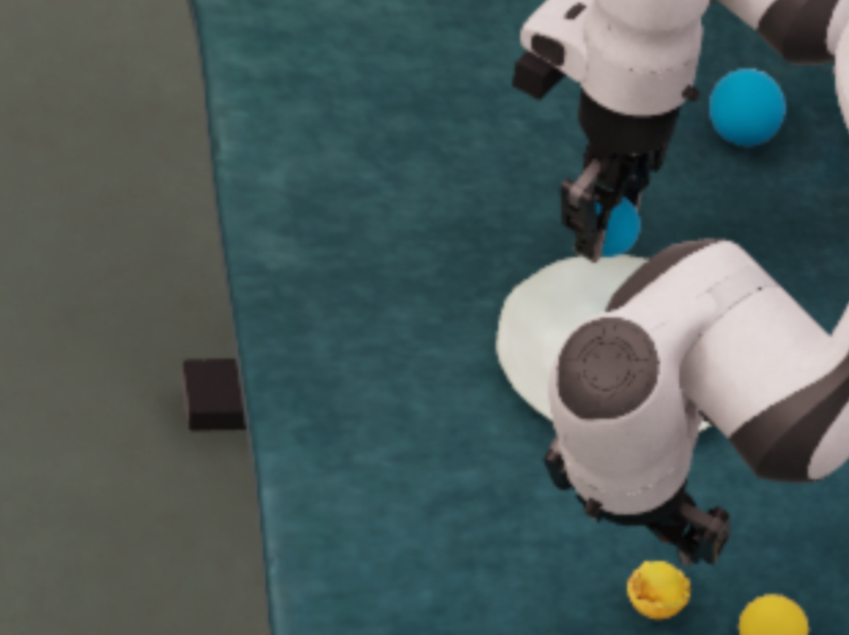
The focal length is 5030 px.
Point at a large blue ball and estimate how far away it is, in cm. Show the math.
Position in the image: (743, 105)
Endpoints: (747, 68), (747, 147)
Size in the image = 147 − 68 = 79 px
Actual size ≈ 6.4 cm
Distance from the camera = focal length × actual size / size in the image = 5030 × 6.4 / 79 = 407.5 cm
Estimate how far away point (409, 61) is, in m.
4.089
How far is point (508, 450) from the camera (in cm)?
380.1
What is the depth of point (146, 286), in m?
4.873
